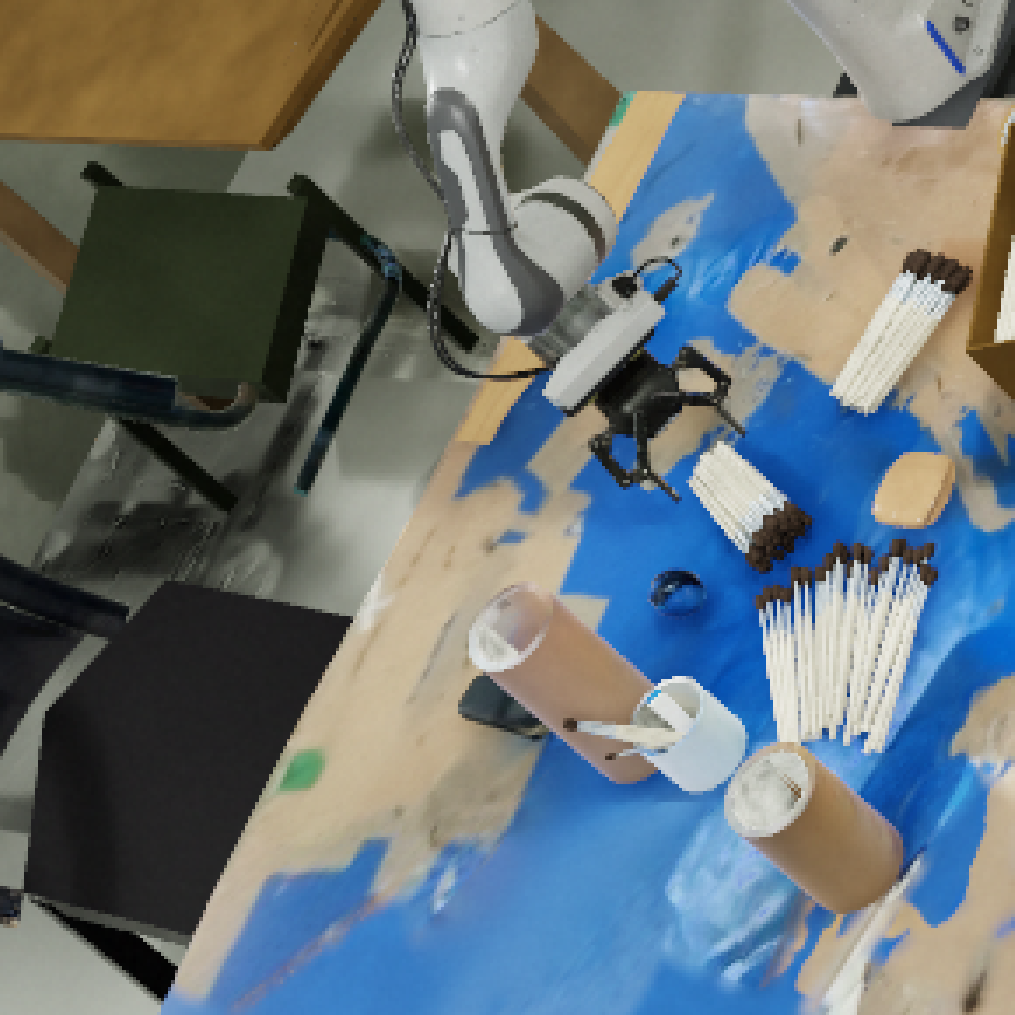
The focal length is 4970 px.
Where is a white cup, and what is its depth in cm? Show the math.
Location: (712, 764)
Endpoints: (658, 765), (720, 704)
Apparent size = sqrt((720 - 658)^2 + (765 - 704)^2) = 87 px
True size ≈ 8.1 cm
Distance = focal length * true size / apparent size = 4970 * 8.1 / 87 = 462.7 cm
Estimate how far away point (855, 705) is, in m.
4.604
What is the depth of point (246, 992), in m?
4.858
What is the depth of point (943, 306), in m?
4.826
